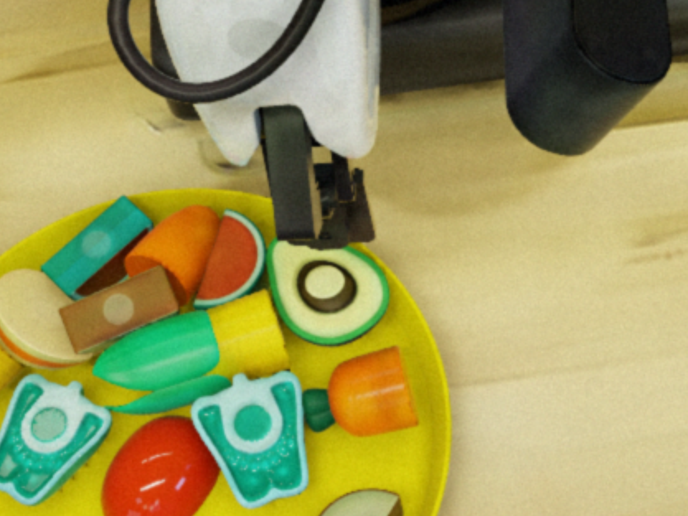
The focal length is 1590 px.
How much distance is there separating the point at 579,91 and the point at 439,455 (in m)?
0.30

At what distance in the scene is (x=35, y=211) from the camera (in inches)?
30.54

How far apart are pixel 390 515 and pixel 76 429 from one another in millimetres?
143

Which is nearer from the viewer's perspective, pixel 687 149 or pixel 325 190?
pixel 325 190

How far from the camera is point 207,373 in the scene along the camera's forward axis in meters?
0.68

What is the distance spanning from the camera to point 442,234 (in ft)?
2.43

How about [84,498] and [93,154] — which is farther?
[93,154]

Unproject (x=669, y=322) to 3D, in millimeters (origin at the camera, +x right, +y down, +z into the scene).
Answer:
(145, 29, 705)

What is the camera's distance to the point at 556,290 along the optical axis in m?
0.72

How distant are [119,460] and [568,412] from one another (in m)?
0.20

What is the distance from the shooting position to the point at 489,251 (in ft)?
2.41

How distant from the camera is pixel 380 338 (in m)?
0.71

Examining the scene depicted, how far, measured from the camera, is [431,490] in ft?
2.18

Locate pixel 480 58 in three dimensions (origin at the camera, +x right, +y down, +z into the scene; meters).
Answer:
(0.064, -0.093, 0.743)

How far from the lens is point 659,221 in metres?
0.73

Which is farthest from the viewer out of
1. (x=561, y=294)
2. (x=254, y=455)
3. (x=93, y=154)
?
(x=93, y=154)

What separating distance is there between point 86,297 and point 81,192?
0.309ft
